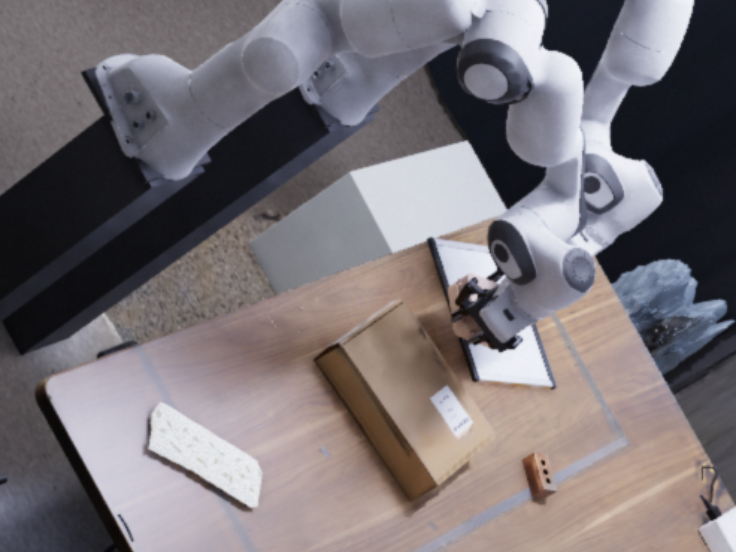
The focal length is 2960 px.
**distance from the brown cardboard box near x=387, y=382 to point x=611, y=518 (meters)? Round it.**
0.6 meters

**Depth of the white patterned slab near x=226, y=476 from the viewer (meters)? Round it.**
4.4 meters

**Range to the brown cardboard box near x=387, y=382 (meters)? Round it.**
4.7 meters

**How far away does point x=344, y=66 sit from the point where this was shot (meters)? Round it.**
5.0 meters

**So how far away from us is the small red brick near x=541, y=476 in this picture (meters)? Round it.**
5.0 meters

**Of point x=75, y=318 and point x=696, y=61, which lies nearer to the camera?**
point x=75, y=318

**Depth estimate for point x=438, y=399, please. (Unit: meters) Round it.**
4.8 meters

**Find the distance between point x=194, y=524 and the camera. (Unit: meters) Round it.**
4.4 meters

